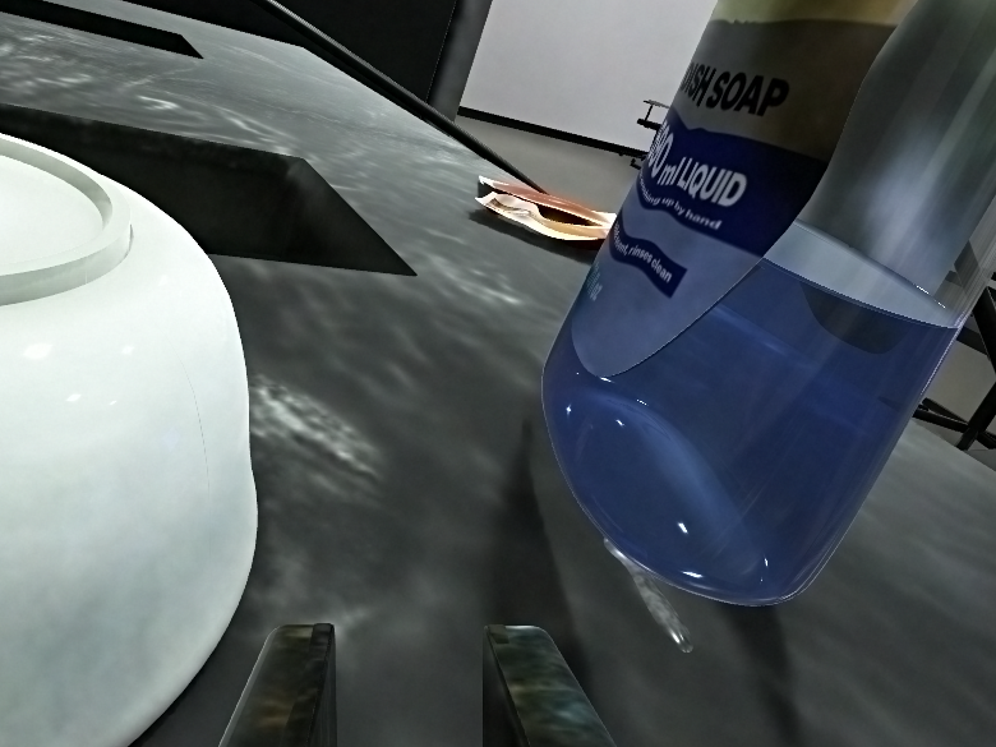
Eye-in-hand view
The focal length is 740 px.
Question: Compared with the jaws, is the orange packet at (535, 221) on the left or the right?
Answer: Right.

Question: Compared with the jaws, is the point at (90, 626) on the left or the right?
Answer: Left.

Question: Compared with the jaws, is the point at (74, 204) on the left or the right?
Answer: Left.

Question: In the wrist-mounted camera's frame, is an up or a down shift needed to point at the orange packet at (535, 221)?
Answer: Up.

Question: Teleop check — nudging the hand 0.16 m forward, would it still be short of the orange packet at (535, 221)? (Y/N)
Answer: Y.

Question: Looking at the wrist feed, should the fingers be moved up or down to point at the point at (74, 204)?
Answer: Up.

